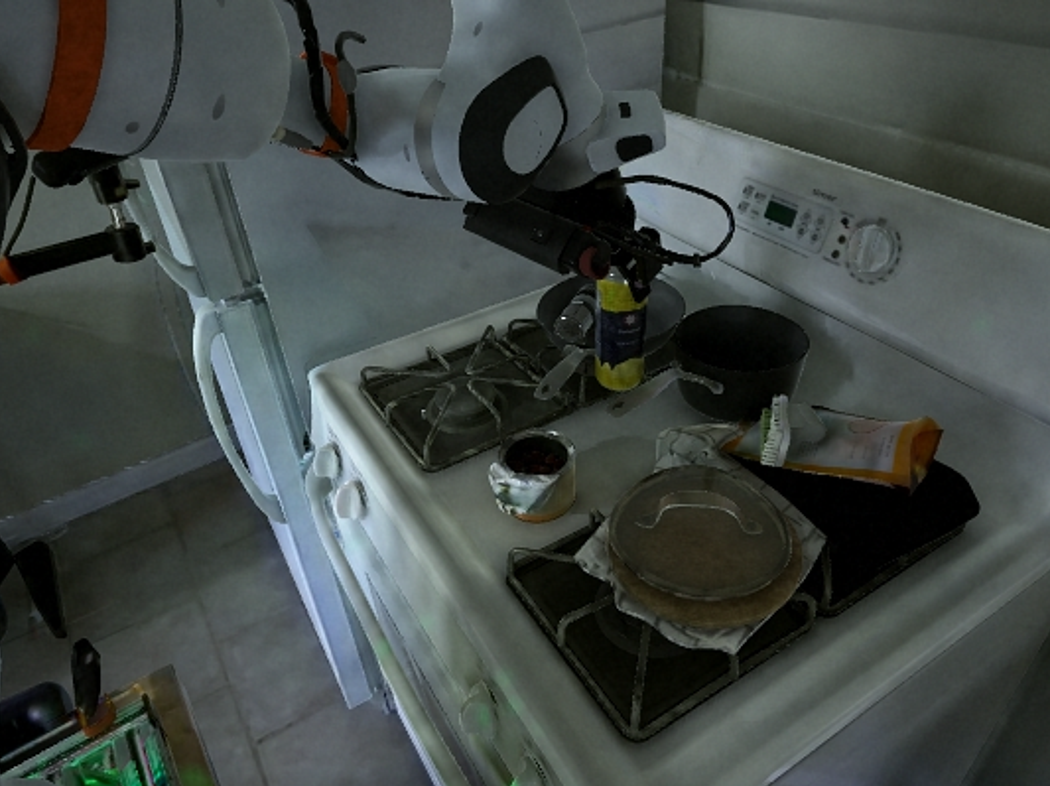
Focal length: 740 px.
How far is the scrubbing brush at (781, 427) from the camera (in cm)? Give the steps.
Physical span ~ 6.6 cm
Edges: (760, 442), (811, 408)
Apparent span = sqrt((811 - 760)**2 + (442 - 408)**2) = 61 px
Depth = focal length * physical span / apparent span = 740 * 6.6 / 61 = 80.1 cm
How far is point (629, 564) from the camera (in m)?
0.670
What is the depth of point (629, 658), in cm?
68.5
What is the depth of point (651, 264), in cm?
71.6
